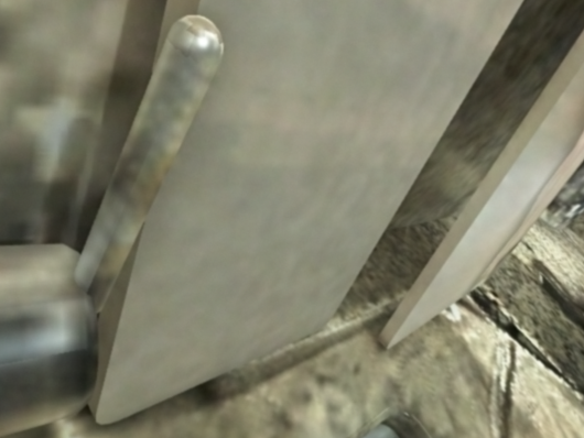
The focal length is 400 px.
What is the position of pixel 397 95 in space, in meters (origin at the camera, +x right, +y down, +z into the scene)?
(0.037, -0.043, 0.142)

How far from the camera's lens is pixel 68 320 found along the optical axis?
8.5 cm

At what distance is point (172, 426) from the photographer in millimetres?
162

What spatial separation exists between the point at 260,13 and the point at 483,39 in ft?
0.35

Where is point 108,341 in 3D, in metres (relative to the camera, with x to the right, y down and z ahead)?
(-0.058, 0.039, 0.127)

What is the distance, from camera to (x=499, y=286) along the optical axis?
40.5cm

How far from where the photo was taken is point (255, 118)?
0.349 ft

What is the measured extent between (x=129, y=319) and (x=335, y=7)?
10.5cm

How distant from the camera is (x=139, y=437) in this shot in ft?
0.51

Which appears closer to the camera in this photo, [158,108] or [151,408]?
[158,108]

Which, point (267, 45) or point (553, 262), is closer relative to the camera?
point (267, 45)

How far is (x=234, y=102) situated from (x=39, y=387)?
0.246 ft

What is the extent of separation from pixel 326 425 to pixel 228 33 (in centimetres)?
18.1

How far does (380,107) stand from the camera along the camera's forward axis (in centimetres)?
14.0

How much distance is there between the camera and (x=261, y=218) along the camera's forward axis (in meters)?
0.13

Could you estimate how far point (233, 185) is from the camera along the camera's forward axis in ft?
0.38

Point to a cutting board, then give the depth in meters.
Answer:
[526, 172], 0.223 meters

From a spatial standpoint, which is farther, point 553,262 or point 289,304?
point 553,262
